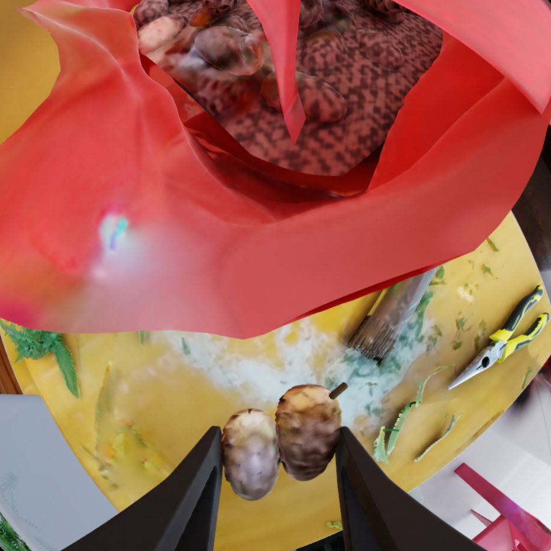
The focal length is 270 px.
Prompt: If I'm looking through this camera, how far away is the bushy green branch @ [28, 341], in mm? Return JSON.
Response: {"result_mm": 177}

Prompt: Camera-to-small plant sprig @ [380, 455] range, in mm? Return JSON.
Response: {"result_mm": 185}

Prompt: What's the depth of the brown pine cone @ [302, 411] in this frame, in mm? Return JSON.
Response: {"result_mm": 84}

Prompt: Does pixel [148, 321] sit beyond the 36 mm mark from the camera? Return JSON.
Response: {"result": false}

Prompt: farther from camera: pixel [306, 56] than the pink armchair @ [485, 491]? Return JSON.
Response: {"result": false}

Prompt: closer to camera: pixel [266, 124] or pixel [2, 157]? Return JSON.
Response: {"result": "pixel [2, 157]"}

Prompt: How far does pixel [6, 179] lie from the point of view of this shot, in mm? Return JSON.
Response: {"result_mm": 17}

